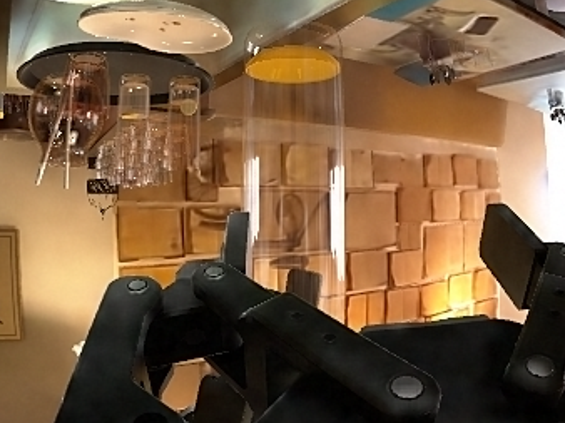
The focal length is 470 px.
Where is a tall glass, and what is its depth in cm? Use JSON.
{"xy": [189, 136], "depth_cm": 81.0}
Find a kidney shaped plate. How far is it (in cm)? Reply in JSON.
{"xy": [127, 27], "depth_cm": 55.9}
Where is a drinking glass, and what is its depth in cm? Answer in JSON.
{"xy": [92, 72], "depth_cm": 66.6}
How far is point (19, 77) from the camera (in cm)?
72.0
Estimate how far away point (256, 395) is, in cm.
9.7
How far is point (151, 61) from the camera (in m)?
0.731
